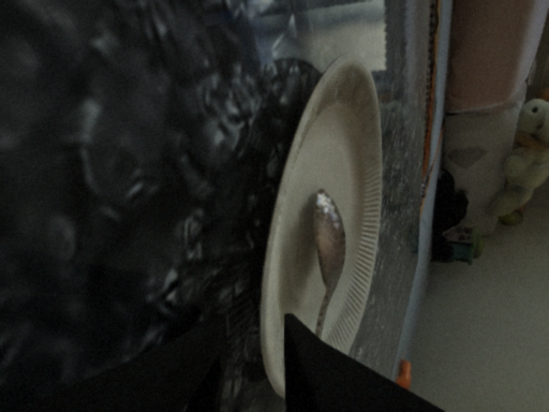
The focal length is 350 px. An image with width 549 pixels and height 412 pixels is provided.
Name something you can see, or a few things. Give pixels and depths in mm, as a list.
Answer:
- long metal spoon (328,231): 168 mm

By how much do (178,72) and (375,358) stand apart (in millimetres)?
455

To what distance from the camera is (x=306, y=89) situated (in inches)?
6.40

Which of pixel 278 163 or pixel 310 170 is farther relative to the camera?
pixel 310 170

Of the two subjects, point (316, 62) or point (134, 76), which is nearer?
point (134, 76)

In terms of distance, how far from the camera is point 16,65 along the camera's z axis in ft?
0.197

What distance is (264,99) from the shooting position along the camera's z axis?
132mm

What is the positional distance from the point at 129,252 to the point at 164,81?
4.4 cm

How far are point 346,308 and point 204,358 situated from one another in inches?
6.87

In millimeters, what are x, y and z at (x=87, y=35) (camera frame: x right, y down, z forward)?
(-38, -34, 70)

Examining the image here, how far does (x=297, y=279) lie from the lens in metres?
0.178

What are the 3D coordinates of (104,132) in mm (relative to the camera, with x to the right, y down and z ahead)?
(-37, -16, 76)

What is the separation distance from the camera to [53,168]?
0.067 metres

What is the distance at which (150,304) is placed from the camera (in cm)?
9.4

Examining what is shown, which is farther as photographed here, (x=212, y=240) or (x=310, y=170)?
(x=310, y=170)

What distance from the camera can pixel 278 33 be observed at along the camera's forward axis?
0.440ft

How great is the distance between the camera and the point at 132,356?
9.1 centimetres

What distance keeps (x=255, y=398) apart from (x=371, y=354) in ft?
0.989
